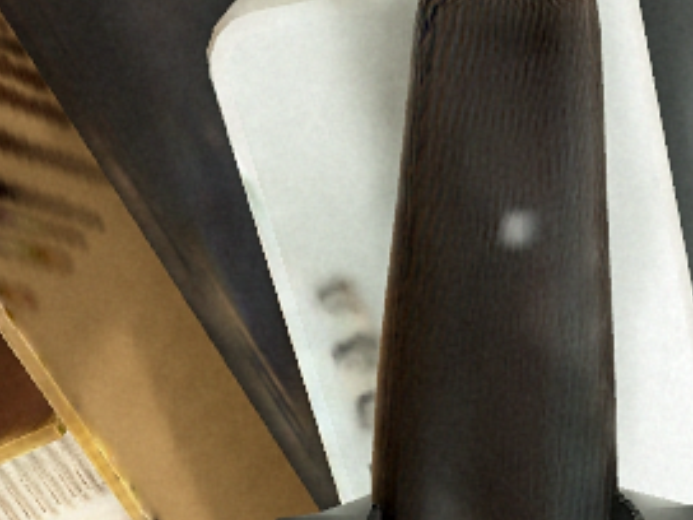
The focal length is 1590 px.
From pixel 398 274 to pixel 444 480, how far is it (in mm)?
29

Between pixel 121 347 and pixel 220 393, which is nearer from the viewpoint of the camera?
pixel 121 347

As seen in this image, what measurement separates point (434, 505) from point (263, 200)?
0.064 m

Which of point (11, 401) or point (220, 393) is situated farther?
point (220, 393)

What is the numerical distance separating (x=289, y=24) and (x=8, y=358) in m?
0.083

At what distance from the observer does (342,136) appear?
24.7 cm

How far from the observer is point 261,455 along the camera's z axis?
0.290m

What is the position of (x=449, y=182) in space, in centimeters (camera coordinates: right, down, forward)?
(1.3, -1.0, 19.7)

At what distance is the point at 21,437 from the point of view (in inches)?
9.47

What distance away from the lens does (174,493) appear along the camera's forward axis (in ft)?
0.840

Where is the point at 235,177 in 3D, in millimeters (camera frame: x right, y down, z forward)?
(-19, -14, 277)

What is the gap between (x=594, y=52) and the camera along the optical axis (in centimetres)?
19.9

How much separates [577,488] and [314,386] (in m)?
0.063

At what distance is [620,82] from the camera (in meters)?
0.237

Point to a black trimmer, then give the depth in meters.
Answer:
[482,434], 0.209 meters

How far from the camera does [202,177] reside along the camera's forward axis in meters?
0.278

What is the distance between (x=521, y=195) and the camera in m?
0.198
